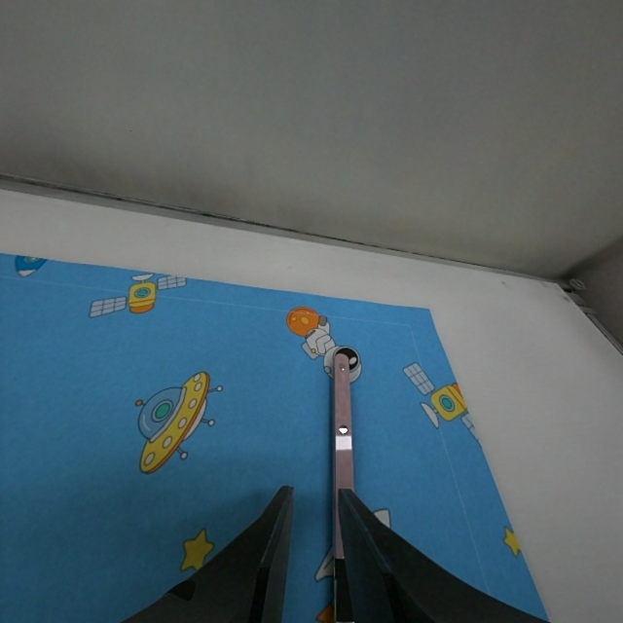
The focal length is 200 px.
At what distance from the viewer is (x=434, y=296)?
0.255 meters

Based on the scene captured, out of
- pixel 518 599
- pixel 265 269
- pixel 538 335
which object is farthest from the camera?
pixel 538 335

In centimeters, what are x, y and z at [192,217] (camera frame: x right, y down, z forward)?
(-16.3, -12.8, 27.6)

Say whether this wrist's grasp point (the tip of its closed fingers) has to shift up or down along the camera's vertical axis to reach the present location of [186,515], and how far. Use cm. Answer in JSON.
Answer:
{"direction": "down", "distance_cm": 2.9}

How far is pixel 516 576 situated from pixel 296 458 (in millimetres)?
147

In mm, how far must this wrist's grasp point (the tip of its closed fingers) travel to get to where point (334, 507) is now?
38

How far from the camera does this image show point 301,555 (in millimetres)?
110

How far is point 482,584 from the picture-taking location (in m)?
0.117

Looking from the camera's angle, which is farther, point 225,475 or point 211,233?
point 211,233

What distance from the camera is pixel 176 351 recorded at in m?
0.159

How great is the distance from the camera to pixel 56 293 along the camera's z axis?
0.168 m

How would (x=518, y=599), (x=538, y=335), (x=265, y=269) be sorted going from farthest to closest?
1. (x=538, y=335)
2. (x=265, y=269)
3. (x=518, y=599)

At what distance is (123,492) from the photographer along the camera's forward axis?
11.2 cm

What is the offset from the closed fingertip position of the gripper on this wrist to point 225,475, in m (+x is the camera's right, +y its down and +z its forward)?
(-0.055, 0.017, 0.025)

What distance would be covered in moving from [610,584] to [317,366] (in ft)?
0.747

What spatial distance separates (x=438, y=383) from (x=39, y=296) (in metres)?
0.346

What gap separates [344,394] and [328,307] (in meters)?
0.089

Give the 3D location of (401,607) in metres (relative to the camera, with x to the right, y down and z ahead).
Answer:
(0.018, 0.060, 0.041)

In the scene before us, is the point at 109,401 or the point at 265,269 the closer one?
the point at 109,401

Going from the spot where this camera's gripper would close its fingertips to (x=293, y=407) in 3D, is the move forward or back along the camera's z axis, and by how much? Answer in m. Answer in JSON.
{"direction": "forward", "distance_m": 0.053}

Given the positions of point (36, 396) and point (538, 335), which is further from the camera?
point (538, 335)

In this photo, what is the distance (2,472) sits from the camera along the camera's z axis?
10.8cm

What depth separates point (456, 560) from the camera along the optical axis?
12.0 centimetres

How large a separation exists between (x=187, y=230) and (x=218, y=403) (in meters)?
0.206

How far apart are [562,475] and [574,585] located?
0.210 feet

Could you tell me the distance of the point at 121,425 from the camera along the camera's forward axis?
0.127 meters

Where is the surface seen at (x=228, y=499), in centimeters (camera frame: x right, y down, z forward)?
(-4.8, 10.9, 11.7)
